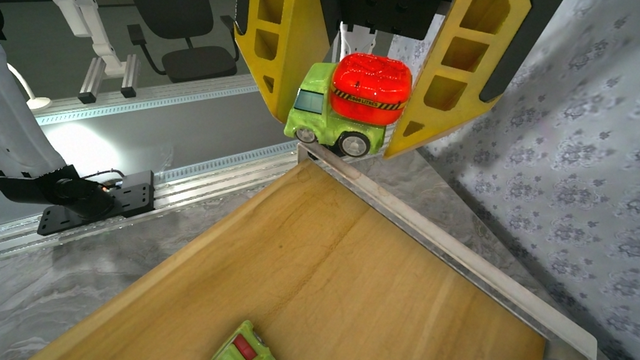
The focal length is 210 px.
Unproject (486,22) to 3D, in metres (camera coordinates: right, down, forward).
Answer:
(0.055, -0.052, 0.068)

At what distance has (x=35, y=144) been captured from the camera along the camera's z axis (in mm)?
341

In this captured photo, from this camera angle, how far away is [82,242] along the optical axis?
44.7 cm

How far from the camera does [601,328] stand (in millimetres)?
438

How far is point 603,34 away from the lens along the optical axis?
0.333m

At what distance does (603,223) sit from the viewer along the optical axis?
1.288 feet

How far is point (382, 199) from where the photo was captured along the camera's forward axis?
0.141 m

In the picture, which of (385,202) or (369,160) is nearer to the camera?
(385,202)

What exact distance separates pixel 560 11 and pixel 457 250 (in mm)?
541

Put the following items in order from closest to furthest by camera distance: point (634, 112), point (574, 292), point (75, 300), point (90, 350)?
point (90, 350) → point (634, 112) → point (75, 300) → point (574, 292)

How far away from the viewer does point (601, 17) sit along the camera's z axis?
33.0 centimetres

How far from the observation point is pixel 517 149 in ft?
1.584

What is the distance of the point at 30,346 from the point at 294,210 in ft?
1.836

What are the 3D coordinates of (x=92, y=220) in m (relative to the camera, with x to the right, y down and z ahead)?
(-0.499, 0.090, 0.453)

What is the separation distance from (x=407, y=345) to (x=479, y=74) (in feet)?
0.441

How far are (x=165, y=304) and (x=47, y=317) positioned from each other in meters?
0.502

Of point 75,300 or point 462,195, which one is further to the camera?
point 462,195
